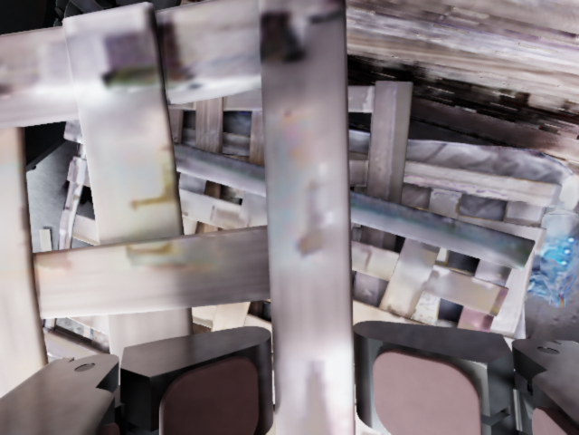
Compute the depth difference, the surface at (89, 241) minus the surface at (499, 391).

252 mm

camera to the surface at (447, 188) distance pls

284 mm

Which has more distance from the camera: the surface at (190, 176) or the surface at (567, 269)?

the surface at (567, 269)

From the camera, how far is the woven lattice tray at (416, 257)?

269 mm

What distance separates the surface at (54, 5) from the camera?

367 mm

Work out how far the surface at (129, 384) is from the camera's viewpoint.

78 mm

